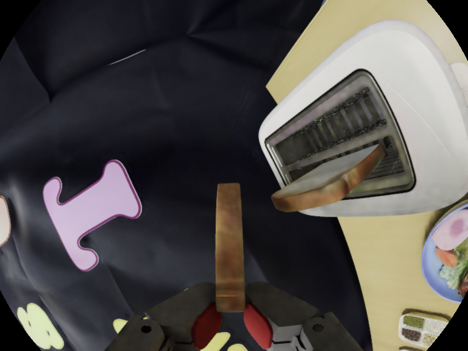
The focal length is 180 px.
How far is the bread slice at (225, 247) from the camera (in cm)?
10.9
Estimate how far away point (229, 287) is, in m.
0.091
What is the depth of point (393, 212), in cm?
9.7
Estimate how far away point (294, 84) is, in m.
0.316
